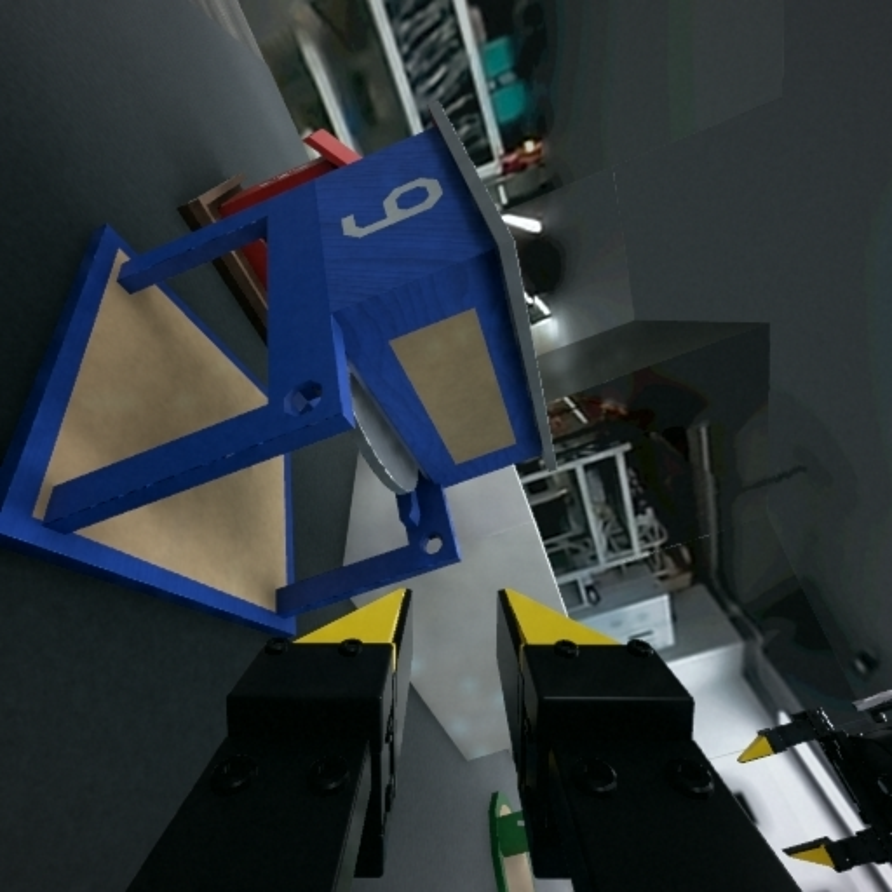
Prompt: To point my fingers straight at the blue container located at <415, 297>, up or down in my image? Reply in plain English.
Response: Needs to go up.

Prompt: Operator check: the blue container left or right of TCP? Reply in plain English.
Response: That's left.

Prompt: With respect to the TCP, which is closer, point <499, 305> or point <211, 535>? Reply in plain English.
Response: I'd say point <499, 305>.

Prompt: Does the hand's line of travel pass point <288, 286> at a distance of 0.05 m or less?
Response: no

